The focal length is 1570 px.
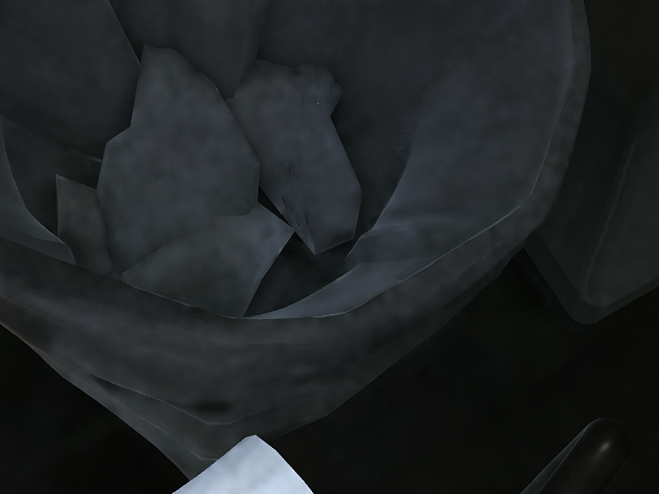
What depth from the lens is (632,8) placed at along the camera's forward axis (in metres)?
0.75

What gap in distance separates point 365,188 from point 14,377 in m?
0.23

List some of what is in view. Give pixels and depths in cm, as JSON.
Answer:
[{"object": "crumpled tissue", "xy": [271, 106], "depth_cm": 70.3}]

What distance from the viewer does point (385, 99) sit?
707mm

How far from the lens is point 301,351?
0.54 meters

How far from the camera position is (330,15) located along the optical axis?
2.330ft

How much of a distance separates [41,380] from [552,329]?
10.95 inches

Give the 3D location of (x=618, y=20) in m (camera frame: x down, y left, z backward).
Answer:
(-0.111, -0.141, -0.767)

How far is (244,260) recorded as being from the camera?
0.68 meters

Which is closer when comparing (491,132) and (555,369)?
(491,132)

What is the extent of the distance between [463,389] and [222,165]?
0.23 metres

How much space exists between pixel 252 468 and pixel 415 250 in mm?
449

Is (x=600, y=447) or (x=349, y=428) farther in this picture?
(x=349, y=428)

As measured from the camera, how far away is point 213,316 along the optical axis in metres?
0.54

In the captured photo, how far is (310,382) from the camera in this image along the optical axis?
22.43 inches

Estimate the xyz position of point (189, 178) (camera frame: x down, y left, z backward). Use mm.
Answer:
(-30, 61, -684)

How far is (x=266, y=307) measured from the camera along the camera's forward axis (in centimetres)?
69.6

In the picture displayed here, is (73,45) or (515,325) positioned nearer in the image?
(73,45)
